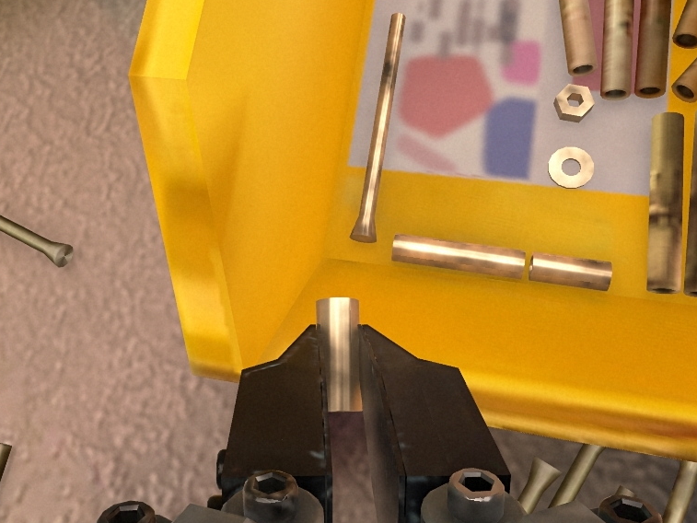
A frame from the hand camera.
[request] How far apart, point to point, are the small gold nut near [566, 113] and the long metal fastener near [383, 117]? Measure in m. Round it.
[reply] Roughly 0.05 m.
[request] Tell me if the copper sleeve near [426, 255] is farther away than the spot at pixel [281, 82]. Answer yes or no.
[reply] yes
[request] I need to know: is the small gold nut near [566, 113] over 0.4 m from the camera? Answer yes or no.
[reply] no
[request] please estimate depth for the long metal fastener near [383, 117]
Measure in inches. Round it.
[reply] 8 in, roughly.
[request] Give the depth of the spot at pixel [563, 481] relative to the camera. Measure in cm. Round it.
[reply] 19 cm.
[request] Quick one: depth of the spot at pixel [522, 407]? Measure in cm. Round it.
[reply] It's roughly 15 cm from the lens.
